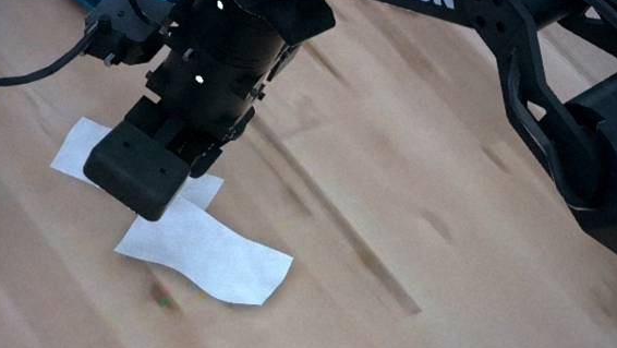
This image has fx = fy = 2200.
Operator: Find the depth of the spot at (x=71, y=338). Report lengths in meters. Round it. Tell me briefly.
Robot: 1.3 m, roughly.
Operator: Where along the depth axis is the spot at (x=274, y=129), counting from the camera (meters)? Round it. Tell me briefly.
Robot: Depth: 1.5 m.
Operator: Distance, the white sheet at (x=200, y=252) to the spot at (x=135, y=131) (meters)? Round it. Tell me briefly.
Robot: Somewhere around 0.1 m.
Operator: Give me the depth of the white sheet at (x=200, y=252). Report lengths in meters. Round it. Tell me briefly.
Robot: Depth: 1.4 m.
